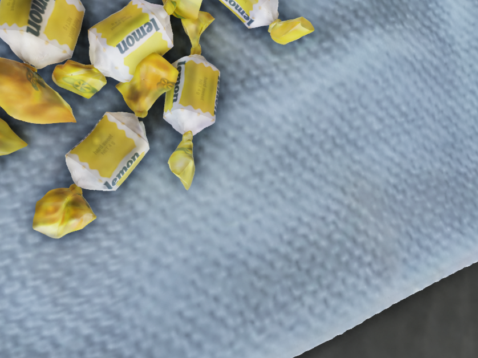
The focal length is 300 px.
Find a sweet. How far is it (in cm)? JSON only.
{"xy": [199, 109], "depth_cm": 8.6}
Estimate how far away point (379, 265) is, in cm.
10.8
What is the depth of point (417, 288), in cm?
11.1
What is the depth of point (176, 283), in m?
0.094
